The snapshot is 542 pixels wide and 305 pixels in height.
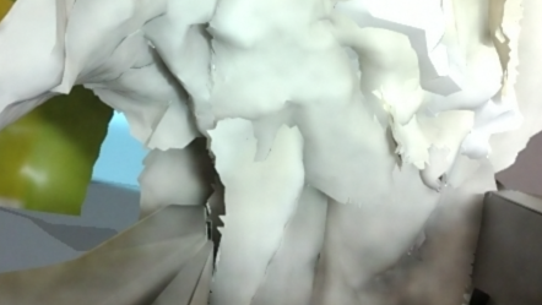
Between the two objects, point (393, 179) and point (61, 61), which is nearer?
point (61, 61)

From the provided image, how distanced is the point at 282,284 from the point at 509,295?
0.018m

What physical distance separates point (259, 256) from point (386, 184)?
0.41 inches

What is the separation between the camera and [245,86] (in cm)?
7.4

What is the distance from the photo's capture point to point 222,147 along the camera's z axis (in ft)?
0.250

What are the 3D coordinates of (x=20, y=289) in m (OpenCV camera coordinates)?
(-0.010, 0.006, 0.045)

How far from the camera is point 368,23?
0.073 meters

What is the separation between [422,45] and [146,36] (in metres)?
0.018

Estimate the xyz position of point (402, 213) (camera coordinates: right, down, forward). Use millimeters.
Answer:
(9, 4, 80)

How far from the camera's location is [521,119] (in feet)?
0.261

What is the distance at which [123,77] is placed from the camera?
0.074m

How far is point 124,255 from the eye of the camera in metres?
0.061

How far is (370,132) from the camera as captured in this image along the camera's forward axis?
0.253 feet

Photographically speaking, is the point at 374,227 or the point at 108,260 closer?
the point at 108,260

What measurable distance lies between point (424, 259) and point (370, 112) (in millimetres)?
12

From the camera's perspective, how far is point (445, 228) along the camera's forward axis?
0.081m

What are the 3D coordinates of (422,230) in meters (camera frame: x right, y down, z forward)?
(0.011, 0.006, 0.082)

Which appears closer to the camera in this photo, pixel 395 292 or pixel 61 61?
pixel 61 61

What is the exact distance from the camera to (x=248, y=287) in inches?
2.98
